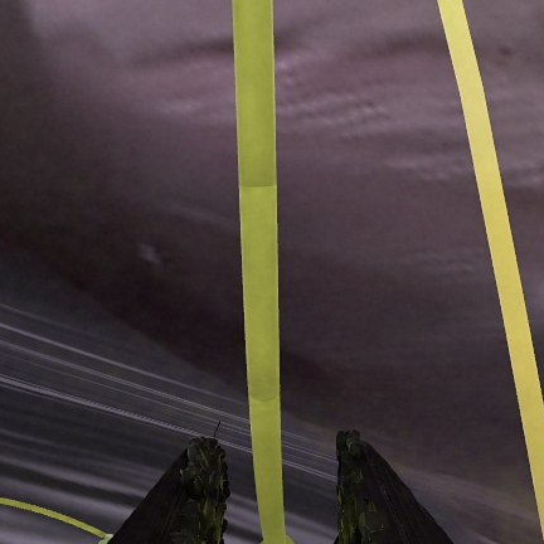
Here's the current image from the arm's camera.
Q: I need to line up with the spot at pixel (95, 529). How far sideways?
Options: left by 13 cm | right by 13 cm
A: left by 13 cm
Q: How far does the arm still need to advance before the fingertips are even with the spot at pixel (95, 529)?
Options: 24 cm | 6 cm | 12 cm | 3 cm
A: 24 cm
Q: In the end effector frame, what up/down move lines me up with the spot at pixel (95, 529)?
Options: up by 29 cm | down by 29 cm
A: down by 29 cm
